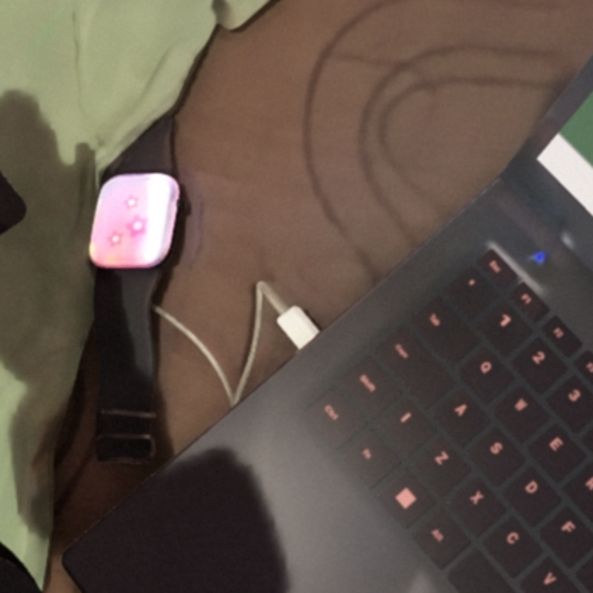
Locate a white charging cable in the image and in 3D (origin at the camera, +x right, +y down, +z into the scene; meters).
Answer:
[299, 327], at (0.001, 0.012, 0.319)

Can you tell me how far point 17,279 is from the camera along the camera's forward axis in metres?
0.355

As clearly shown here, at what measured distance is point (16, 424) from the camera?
33.2 cm

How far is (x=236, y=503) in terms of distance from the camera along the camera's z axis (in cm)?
30.4

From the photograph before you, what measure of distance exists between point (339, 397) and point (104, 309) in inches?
4.21

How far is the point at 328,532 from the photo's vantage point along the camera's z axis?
299 mm

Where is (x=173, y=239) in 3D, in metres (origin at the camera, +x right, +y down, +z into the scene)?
(-0.051, -0.024, 0.340)

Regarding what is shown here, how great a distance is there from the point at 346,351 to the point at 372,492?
0.176 ft

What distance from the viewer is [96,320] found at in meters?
0.341

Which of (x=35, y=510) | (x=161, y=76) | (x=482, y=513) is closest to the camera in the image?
(x=482, y=513)

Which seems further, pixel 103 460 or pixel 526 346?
pixel 103 460

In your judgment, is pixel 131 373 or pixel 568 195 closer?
pixel 568 195

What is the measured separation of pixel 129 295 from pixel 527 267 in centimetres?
16.1

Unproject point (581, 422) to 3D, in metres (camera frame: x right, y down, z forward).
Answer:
(0.106, 0.047, 0.300)

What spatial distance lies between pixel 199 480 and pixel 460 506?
0.097m

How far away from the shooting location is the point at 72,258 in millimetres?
342

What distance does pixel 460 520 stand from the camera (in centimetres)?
29.7

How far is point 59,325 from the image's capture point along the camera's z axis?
344mm

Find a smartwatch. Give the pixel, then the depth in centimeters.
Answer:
(139, 198), 34.4 centimeters
